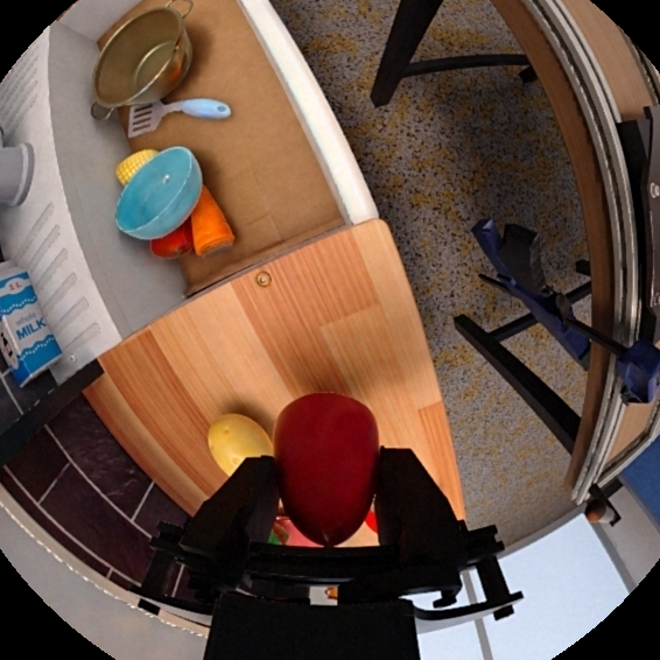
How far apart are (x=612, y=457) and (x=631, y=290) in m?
0.256

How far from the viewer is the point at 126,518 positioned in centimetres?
14.3

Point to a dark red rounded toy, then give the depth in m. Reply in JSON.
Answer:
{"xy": [335, 486], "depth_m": 0.071}

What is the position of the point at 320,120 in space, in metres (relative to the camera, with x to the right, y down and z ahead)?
(-0.005, -0.097, 0.105)

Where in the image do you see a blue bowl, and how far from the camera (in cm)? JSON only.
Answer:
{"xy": [154, 215], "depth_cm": 17.2}

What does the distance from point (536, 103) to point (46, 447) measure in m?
1.103

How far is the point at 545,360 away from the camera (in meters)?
0.742

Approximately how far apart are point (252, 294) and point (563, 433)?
16.44 inches

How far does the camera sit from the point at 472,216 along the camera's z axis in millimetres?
588

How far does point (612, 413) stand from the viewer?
13.7 centimetres

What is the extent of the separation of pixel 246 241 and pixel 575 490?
43.6 cm

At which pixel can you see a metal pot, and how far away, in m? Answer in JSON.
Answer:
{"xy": [132, 74], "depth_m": 0.129}

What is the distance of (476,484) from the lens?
3.191ft

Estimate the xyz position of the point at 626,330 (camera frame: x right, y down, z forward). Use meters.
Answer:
(0.198, 0.004, 0.112)

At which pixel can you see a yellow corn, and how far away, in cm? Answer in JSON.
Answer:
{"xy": [128, 170], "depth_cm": 15.4}

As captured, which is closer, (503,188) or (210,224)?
(210,224)

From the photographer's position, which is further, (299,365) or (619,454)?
(619,454)

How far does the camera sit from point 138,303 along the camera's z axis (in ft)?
0.523

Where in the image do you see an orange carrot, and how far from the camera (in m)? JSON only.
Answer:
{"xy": [210, 224], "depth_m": 0.177}

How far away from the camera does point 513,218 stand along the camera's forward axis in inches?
22.93

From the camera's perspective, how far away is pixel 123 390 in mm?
152
